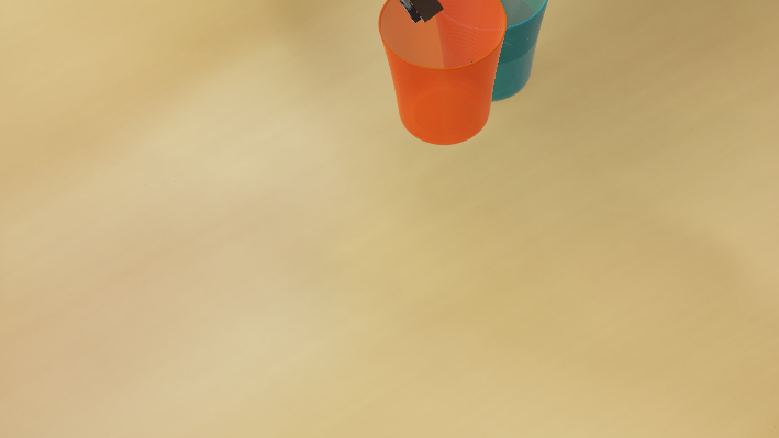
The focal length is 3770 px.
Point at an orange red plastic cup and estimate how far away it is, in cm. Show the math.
Pixel: (440, 102)
Edge pixels: (391, 72), (501, 46)
Span in the image = sqrt((501 - 391)^2 + (72 - 46)^2) = 113 px
Actual span: about 6.8 cm
Distance = focal length * actual span / span in the image = 3770 * 6.8 / 113 = 226.9 cm
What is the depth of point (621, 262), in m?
2.250
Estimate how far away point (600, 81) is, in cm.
234.4
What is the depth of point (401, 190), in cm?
228.1
